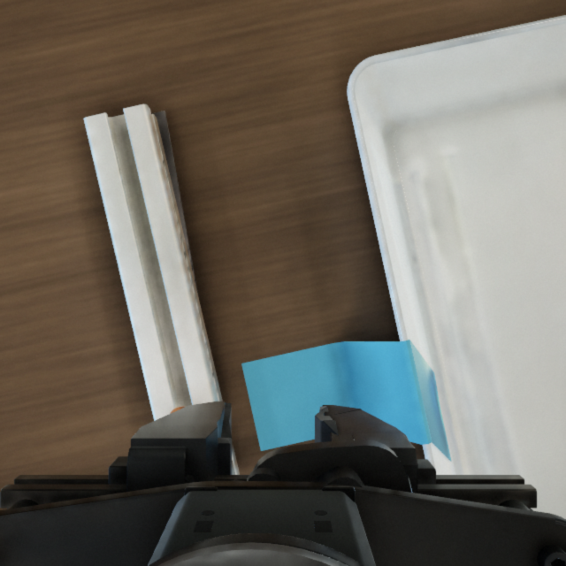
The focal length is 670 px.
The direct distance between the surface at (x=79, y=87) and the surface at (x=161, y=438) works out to 14.4 centimetres.
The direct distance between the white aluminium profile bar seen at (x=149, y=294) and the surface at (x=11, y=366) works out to 5.9 centimetres.
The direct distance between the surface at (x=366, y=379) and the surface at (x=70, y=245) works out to 10.7 centimetres.
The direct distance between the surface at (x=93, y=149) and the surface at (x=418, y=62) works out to 10.0 centimetres.
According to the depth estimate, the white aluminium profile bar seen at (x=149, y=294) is 20.4 centimetres from the camera.
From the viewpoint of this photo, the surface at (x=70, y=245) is 22.4 centimetres away.
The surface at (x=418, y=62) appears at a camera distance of 19.5 centimetres.
